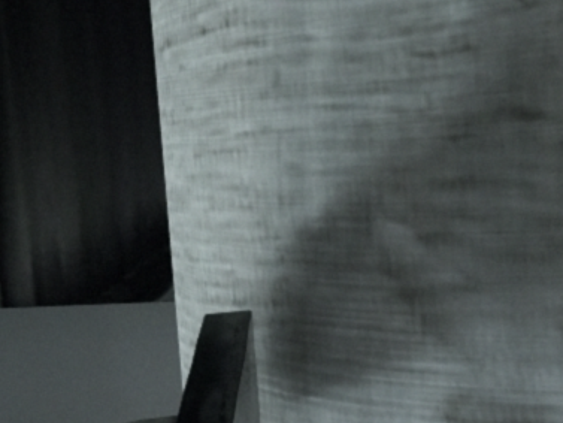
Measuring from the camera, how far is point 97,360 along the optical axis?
1.393 meters

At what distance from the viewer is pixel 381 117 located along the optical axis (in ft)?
0.476

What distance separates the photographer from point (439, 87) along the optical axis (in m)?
0.139

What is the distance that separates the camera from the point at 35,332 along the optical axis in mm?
1397

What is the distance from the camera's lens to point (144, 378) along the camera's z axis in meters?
1.390

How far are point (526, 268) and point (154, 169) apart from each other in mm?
1194

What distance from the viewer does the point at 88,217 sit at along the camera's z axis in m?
1.337

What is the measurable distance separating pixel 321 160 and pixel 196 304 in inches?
1.85

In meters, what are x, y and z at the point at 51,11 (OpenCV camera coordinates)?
(-0.278, -0.241, 1.302)

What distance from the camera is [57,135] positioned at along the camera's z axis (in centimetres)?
132.6

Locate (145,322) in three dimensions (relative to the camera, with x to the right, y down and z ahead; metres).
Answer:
(-0.177, 0.144, 1.378)

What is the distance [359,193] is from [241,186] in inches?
0.98

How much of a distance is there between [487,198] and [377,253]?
0.062ft

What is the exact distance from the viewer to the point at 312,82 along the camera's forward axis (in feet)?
0.497

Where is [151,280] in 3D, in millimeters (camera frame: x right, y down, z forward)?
(-164, 87, 1338)

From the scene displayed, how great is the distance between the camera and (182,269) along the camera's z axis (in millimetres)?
192

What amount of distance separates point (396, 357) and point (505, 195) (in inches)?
1.15
